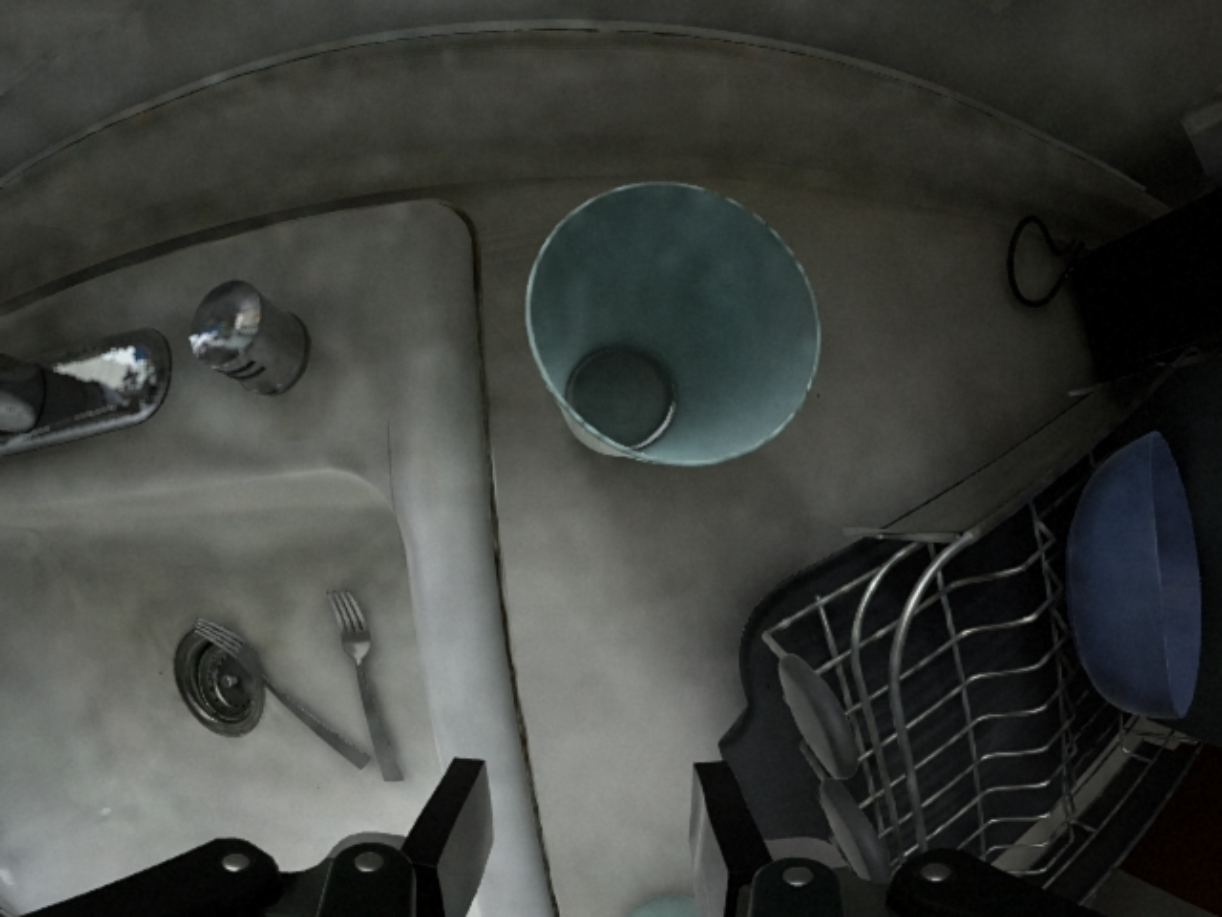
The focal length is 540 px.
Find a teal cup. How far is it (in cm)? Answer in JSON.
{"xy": [684, 375], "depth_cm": 25.5}
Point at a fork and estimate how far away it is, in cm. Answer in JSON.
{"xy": [356, 757], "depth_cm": 39.8}
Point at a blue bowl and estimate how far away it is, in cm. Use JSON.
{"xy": [1108, 564], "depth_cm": 18.1}
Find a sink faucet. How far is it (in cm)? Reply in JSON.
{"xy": [79, 396], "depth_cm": 20.8}
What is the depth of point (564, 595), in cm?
26.2
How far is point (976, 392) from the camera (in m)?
0.31
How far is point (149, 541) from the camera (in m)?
0.38
